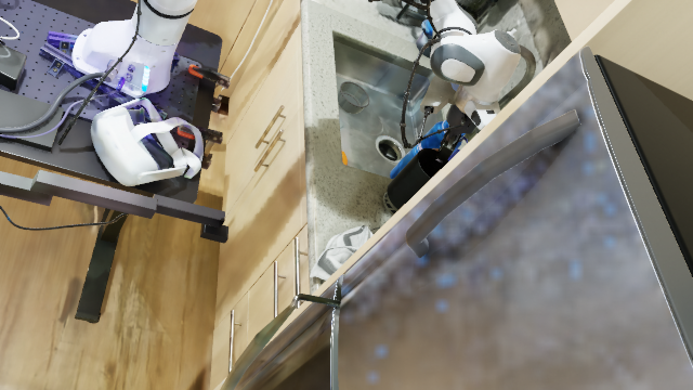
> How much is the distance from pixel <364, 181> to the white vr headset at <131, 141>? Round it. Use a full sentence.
In the real scene, pixel <364, 181> and the white vr headset at <131, 141> are separated by 2 feet, point to point.
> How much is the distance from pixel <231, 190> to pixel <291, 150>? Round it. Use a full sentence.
In the real scene, pixel <231, 190> and pixel <291, 150> are separated by 2 feet, point to point.
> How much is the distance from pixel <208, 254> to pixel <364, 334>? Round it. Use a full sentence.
In the real scene, pixel <208, 254> and pixel <364, 334> are separated by 5 feet, point to point.
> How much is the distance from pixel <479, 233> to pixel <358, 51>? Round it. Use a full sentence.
In the real scene, pixel <479, 233> and pixel <358, 51> are separated by 5 feet, point to point.
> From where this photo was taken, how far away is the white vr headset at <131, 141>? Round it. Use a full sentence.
The photo places the white vr headset at <131, 141> at a depth of 4 feet.
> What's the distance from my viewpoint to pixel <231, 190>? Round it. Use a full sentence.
Looking through the camera, pixel <231, 190> is about 7 feet away.
